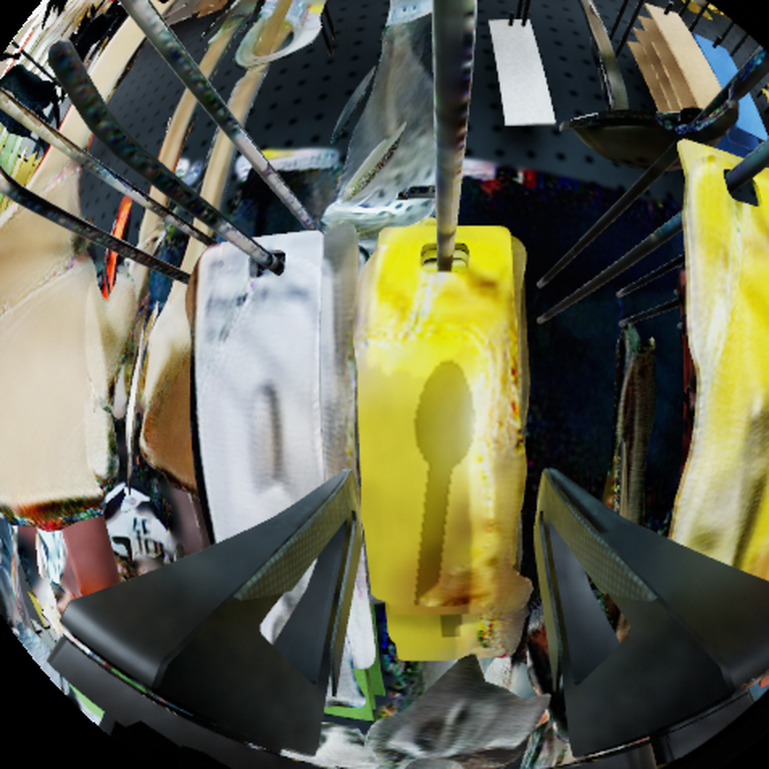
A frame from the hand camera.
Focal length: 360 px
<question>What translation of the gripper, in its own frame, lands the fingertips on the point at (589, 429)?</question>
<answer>12.4 centimetres right, 9.6 centimetres down and 16.6 centimetres forward</answer>
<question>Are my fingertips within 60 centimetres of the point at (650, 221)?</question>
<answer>yes</answer>
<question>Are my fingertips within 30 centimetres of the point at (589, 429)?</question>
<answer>yes</answer>
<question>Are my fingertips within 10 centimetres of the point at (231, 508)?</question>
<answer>yes</answer>
